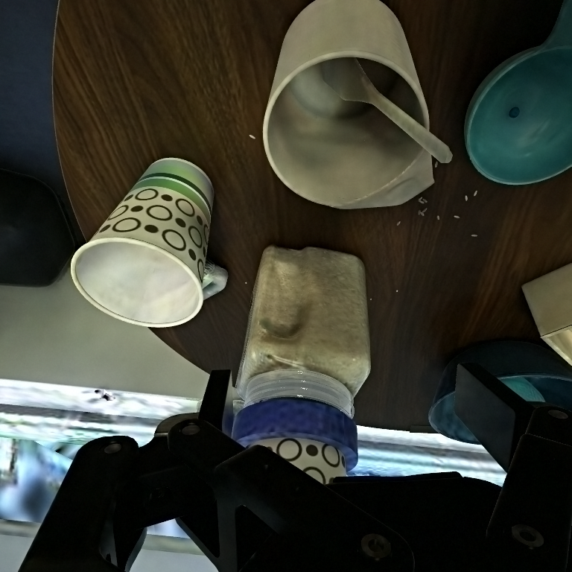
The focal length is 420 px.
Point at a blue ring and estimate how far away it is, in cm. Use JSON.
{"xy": [279, 420], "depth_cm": 29.2}
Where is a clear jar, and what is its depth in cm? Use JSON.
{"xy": [287, 296], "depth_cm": 36.1}
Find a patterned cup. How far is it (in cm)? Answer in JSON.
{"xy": [161, 209], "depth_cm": 28.1}
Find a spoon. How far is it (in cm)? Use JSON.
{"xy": [345, 76], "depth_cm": 24.5}
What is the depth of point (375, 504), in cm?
8.7
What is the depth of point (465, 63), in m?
0.27
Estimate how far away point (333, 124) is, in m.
0.29
